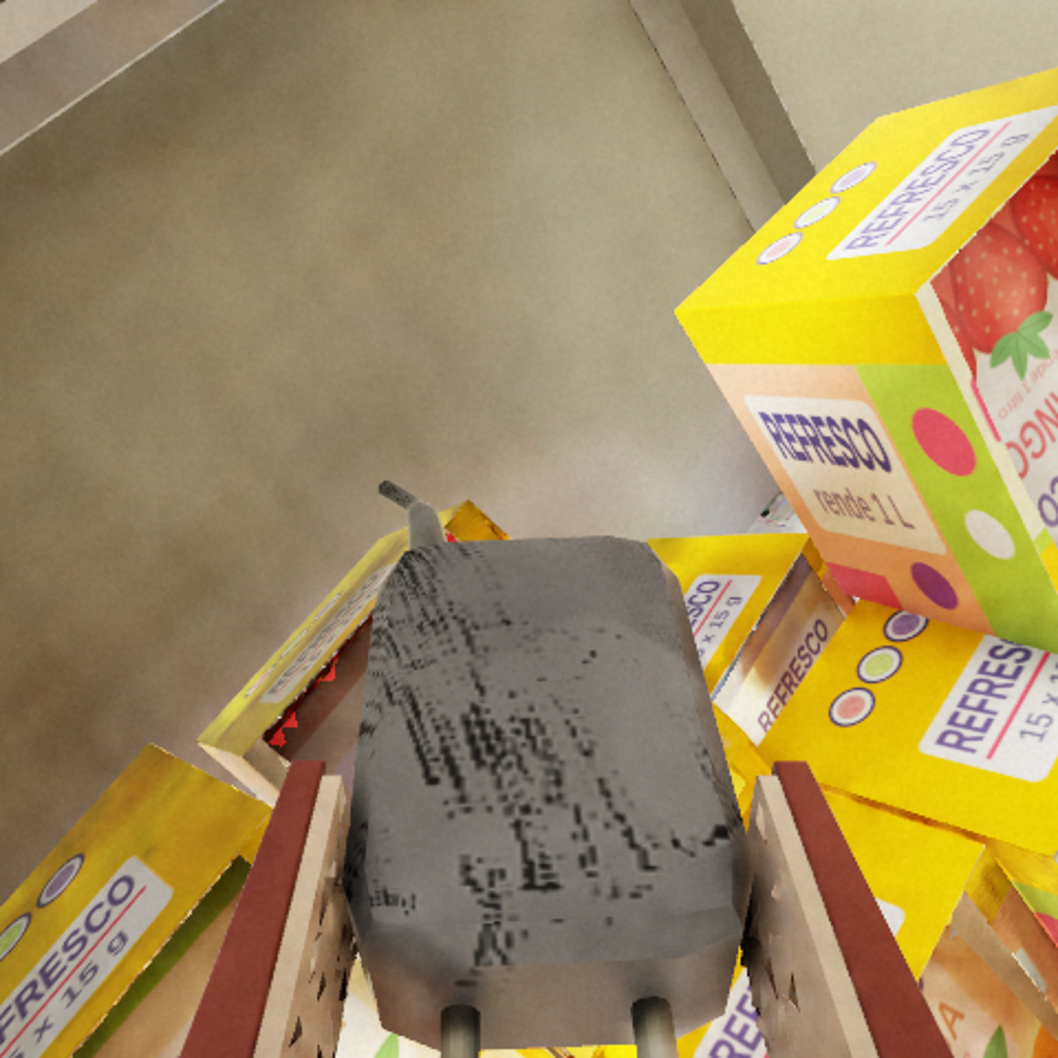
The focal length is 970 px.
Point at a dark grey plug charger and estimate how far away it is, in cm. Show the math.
Position in the image: (521, 739)
Edges: (531, 1049), (581, 537)
Apparent span = √((581 - 531)² + (1049 - 537)²) = 514 px
Physical span ≈ 6.1 cm
Depth = focal length · physical span / apparent span = 970 · 6.1 / 514 = 11.5 cm
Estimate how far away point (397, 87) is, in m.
0.447
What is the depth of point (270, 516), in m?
0.428
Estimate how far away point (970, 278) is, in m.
0.241
